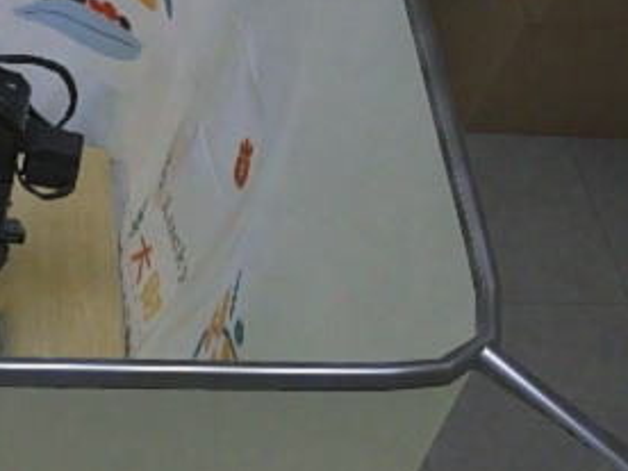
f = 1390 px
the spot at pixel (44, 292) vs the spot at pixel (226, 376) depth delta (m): 1.10
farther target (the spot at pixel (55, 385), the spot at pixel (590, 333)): spot at pixel (590, 333)
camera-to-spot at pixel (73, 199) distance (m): 1.95
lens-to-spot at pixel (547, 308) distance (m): 3.09
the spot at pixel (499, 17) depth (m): 3.18
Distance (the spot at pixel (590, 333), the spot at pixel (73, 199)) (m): 1.50
